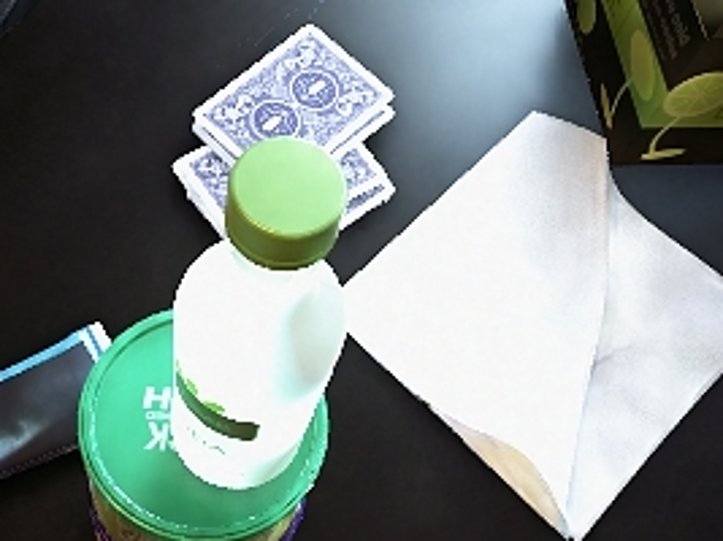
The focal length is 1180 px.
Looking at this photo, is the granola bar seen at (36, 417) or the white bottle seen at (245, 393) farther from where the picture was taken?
The granola bar, by depth.
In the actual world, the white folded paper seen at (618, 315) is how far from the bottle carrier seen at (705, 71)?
12.1 cm
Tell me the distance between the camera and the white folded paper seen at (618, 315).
That's 59.0 cm.
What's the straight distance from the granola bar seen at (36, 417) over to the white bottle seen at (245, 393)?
23.3 cm
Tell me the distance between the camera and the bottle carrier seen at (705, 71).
Roughly 56.6 cm from the viewpoint.
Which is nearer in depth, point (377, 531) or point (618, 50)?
Should be point (377, 531).
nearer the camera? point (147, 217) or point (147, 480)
It's point (147, 480).
